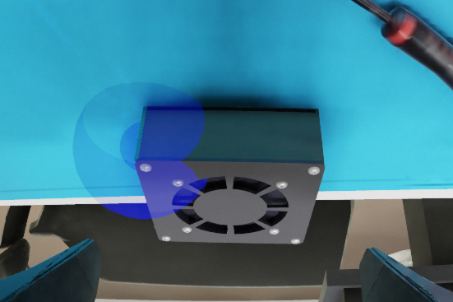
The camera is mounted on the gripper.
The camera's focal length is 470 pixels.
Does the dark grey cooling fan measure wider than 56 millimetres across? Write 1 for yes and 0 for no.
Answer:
1
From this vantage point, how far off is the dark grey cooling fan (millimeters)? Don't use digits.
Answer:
One hundred sixty-seven millimetres
